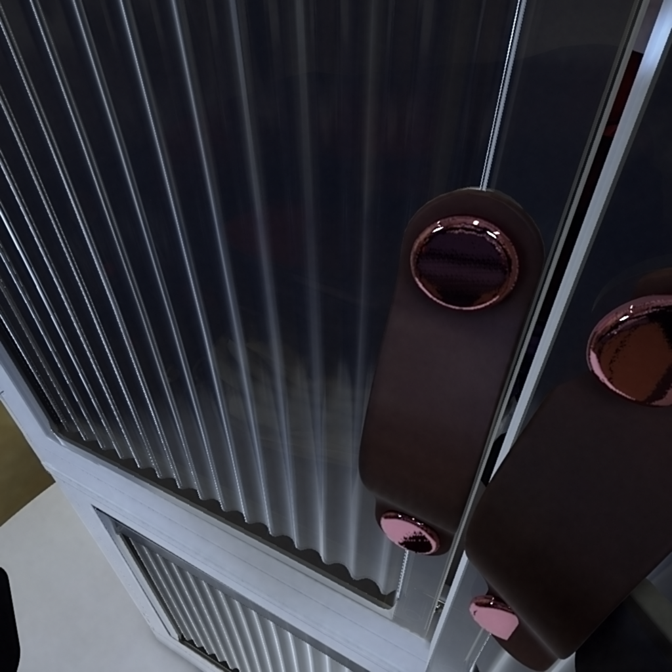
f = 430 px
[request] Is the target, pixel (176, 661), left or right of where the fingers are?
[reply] left
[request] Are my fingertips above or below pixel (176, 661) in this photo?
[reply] above
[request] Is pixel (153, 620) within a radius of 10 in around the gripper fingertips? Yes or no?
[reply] no
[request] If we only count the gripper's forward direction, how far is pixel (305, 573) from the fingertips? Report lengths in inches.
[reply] 2.9
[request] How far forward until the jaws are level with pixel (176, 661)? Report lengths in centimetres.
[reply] 26.7
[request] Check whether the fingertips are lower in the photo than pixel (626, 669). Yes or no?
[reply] no
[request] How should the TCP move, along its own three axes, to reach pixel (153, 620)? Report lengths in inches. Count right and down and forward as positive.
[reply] [-5.9, 10.0, 9.7]
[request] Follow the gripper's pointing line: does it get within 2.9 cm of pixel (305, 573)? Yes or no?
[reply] no
